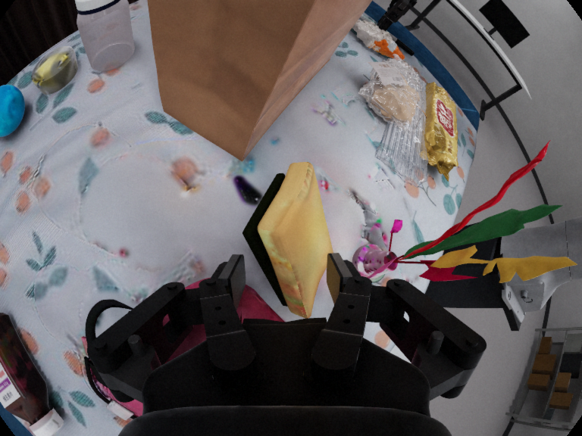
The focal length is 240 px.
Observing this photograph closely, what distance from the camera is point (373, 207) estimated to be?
0.257 metres

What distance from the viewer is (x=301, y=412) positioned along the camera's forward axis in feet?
0.077

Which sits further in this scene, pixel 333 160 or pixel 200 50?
pixel 333 160

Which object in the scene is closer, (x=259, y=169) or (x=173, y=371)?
(x=173, y=371)

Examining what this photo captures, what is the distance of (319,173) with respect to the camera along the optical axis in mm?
243

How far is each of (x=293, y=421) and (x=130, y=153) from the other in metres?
0.234

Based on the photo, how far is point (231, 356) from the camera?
0.176 feet

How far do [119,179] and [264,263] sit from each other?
15.1cm

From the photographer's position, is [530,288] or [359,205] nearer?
[359,205]

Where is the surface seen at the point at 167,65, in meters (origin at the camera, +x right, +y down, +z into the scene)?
(-0.097, -0.119, 0.146)

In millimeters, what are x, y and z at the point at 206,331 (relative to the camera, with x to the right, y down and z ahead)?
(-26, 35, 66)

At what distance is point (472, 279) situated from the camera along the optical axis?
1.253 ft

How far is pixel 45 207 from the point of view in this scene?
0.142 meters

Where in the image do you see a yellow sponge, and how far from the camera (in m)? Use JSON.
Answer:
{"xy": [284, 221], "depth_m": 0.127}

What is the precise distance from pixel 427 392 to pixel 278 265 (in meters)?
0.107

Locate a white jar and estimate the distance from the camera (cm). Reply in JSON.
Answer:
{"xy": [104, 54], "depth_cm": 16.3}

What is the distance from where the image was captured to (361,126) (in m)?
0.281

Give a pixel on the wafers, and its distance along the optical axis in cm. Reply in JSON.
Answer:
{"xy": [439, 126], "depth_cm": 27.8}

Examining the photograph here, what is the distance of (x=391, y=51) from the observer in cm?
32.6

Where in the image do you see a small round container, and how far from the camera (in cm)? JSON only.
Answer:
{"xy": [63, 63], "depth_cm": 14.4}

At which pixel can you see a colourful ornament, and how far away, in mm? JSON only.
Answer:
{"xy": [373, 266], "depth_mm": 213}

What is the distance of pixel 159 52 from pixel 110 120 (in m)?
0.099

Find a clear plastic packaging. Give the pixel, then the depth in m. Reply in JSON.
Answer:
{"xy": [407, 164], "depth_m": 0.257}
